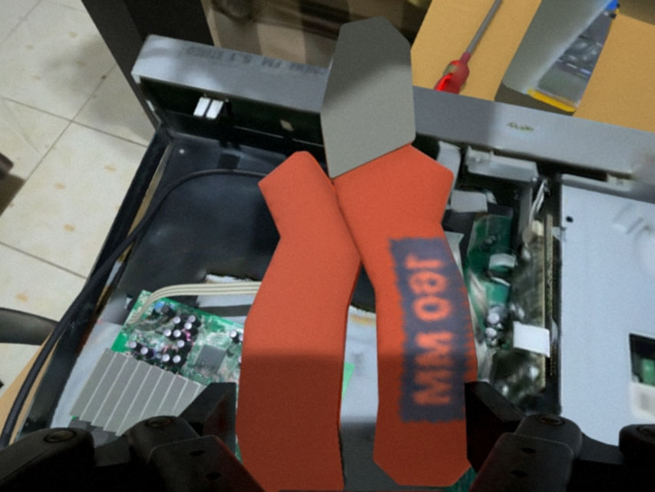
### How far is the thin black wire @ (5, 440) from the orange handled pliers @ (300, 280), in cm?
19.4

### what depth is the spot at pixel (312, 311) at
[cm]
14.4

### Please report the distance between the lens and the orange handled pliers @ (300, 280). [cm]
14.5

### Give me the range from the camera to the red handled screwdriver @ (450, 81). [cm]
46.4

